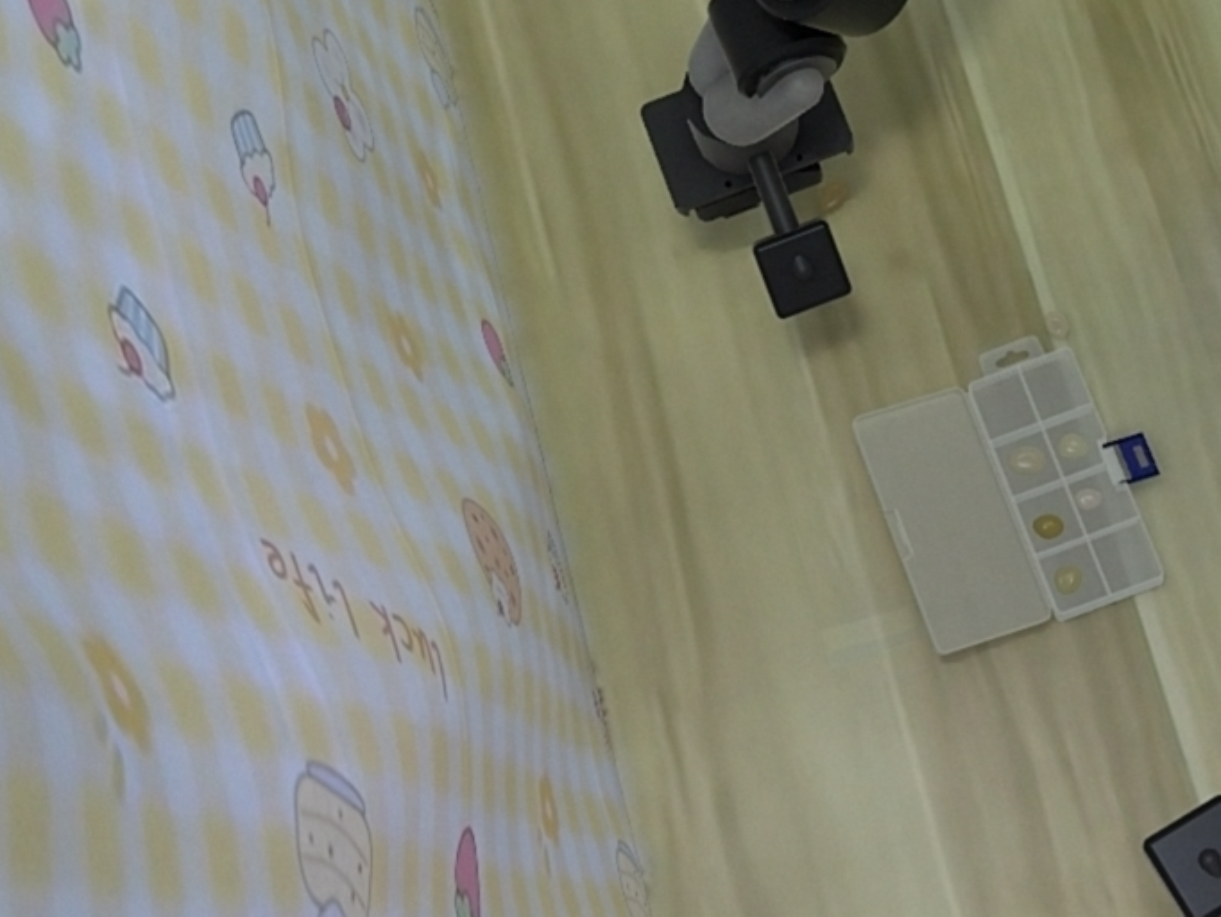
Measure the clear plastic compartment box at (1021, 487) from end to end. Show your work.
Real size ≈ 15.3 cm
Endpoints: (891, 536), (1145, 441)
Size in pixels = √((1145 - 891)² + (536 - 441)²) = 271 px
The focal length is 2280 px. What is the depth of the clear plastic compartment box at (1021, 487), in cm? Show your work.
Depth = focal length × real size / size in pixels = 2280 × 15.3 / 271 = 128.7 cm
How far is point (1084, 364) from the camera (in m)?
1.283
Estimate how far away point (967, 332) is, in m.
1.296
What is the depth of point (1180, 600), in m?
1.236
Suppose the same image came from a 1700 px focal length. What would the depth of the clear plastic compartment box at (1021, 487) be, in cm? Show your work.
Depth = focal length × real size / size in pixels = 1700 × 15.3 / 271 = 96.0 cm
